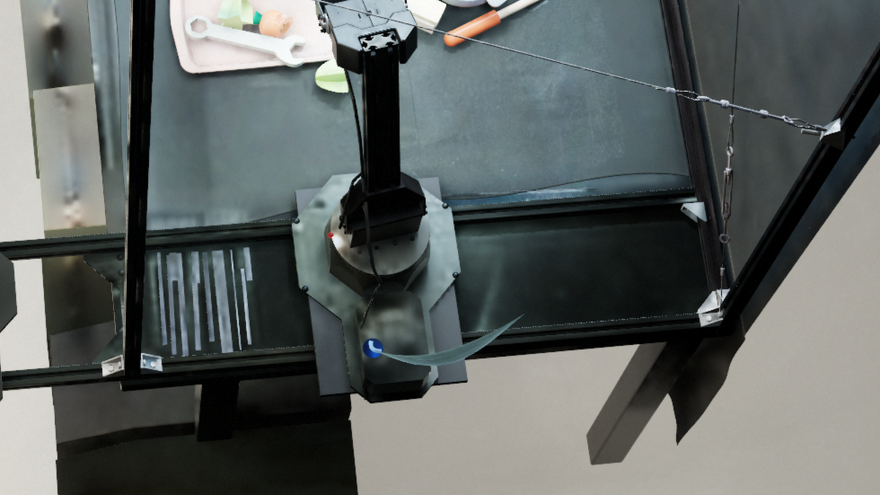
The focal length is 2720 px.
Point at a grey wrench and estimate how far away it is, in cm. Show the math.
Position in the image: (279, 46)
Opposite edges: (185, 28), (290, 50)
Apparent size = sqrt((290 - 185)**2 + (50 - 28)**2) = 107 px
Actual size ~ 14.0 cm
Depth = focal length * actual size / apparent size = 2720 * 14.0 / 107 = 355.9 cm
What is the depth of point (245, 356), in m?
3.36
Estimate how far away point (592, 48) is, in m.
3.58
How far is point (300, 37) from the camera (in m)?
3.53
